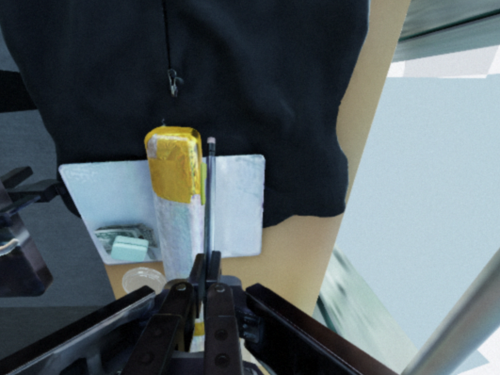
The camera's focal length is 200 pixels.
Tell me the width of the small mint-green block in the real world.
52mm.
